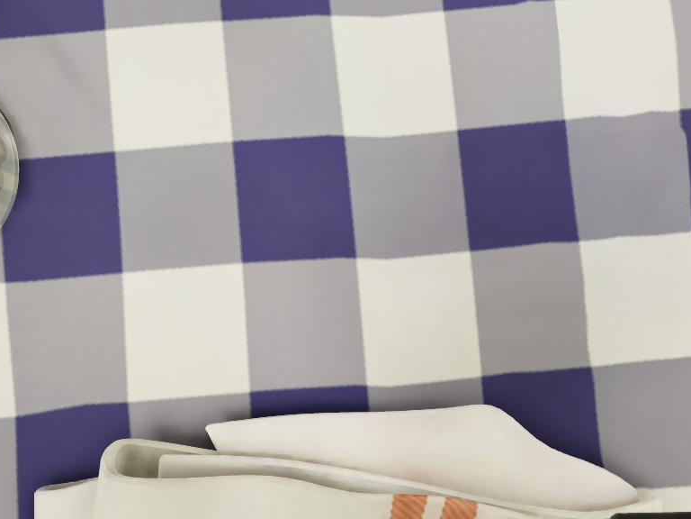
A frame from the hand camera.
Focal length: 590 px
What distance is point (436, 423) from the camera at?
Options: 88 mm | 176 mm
176 mm
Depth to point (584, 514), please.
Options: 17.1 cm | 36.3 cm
17.1 cm
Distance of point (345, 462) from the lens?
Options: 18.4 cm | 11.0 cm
18.4 cm
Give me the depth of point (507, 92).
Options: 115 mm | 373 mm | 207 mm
207 mm
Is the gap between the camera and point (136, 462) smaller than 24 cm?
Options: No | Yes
Yes
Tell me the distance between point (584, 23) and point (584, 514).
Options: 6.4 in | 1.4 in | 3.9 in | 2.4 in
6.4 in
